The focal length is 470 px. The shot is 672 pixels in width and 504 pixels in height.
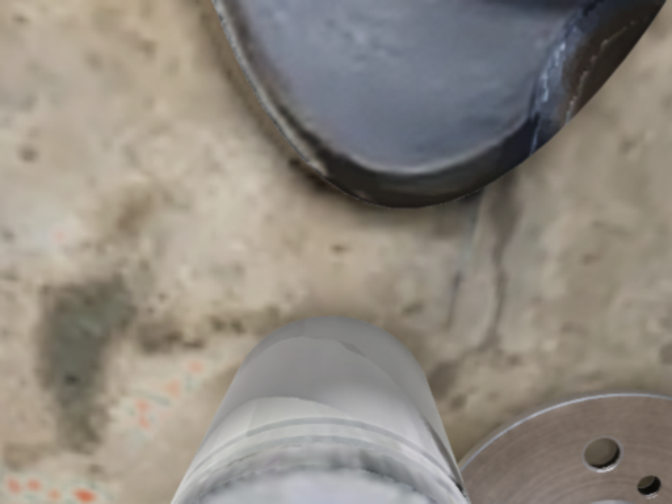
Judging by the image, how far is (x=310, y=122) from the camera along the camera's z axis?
0.103 meters

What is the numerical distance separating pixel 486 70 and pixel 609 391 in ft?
0.305

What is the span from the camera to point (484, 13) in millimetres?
98

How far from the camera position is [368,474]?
6.5cm

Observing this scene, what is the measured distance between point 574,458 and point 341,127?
111 mm

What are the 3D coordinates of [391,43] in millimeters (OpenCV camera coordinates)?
(12, -44, 99)

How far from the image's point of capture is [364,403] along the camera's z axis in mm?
83

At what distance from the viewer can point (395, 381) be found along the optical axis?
0.098 m

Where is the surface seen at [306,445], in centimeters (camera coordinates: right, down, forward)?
(-0.4, 2.9, 6.9)

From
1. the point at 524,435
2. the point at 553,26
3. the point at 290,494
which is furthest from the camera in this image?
the point at 524,435

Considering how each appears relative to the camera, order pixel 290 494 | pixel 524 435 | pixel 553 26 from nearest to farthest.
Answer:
pixel 290 494
pixel 553 26
pixel 524 435

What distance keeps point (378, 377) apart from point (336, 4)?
0.255 ft

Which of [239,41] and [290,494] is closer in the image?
[290,494]

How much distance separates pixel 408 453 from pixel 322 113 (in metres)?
0.070

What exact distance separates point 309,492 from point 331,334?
0.163ft

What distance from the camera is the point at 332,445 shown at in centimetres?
6.9

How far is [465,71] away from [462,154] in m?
0.017

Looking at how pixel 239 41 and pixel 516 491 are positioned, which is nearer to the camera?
pixel 239 41

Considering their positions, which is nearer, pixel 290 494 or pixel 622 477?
pixel 290 494

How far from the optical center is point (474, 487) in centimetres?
13.4

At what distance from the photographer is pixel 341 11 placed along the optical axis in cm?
9.8

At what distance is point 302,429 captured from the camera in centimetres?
7.3

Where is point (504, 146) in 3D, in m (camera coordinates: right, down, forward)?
(0.037, -0.023, 0.104)
